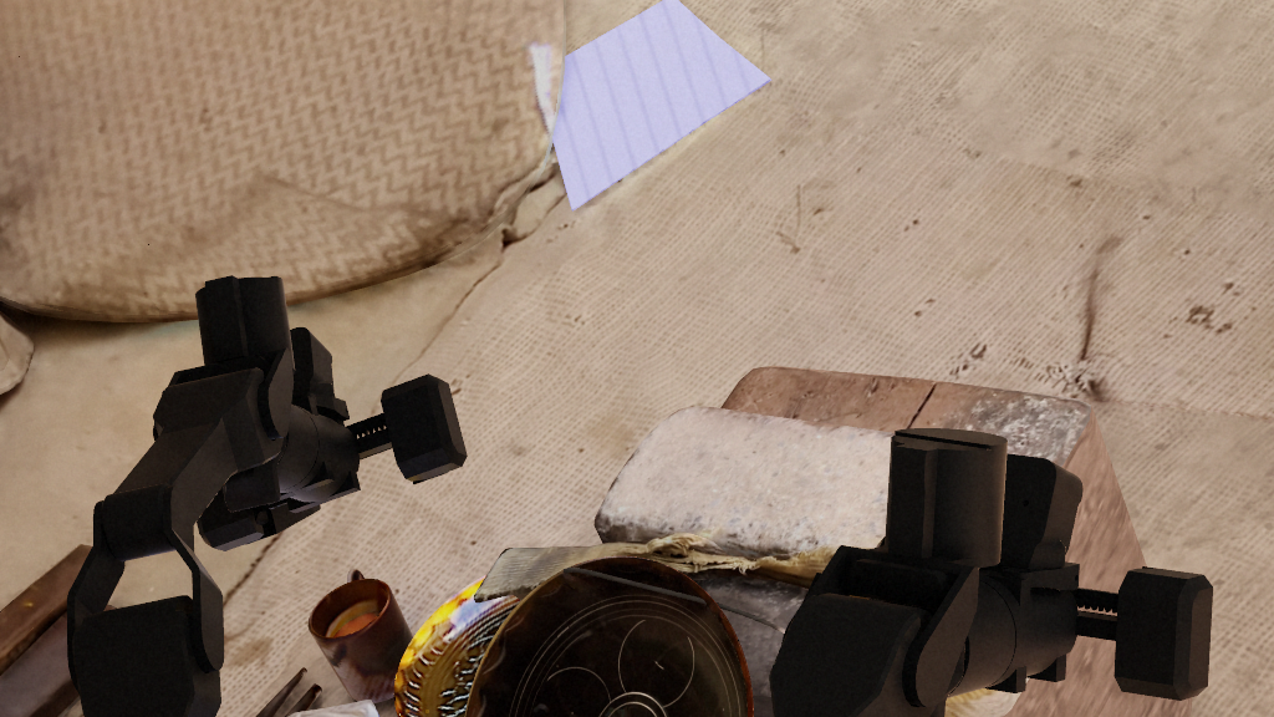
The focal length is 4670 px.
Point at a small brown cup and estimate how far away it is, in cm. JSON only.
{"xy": [362, 630], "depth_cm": 319.6}
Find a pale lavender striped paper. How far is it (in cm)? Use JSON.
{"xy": [595, 132], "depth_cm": 367.3}
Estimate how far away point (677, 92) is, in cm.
367.0
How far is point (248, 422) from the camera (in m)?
2.856
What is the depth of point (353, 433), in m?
3.047
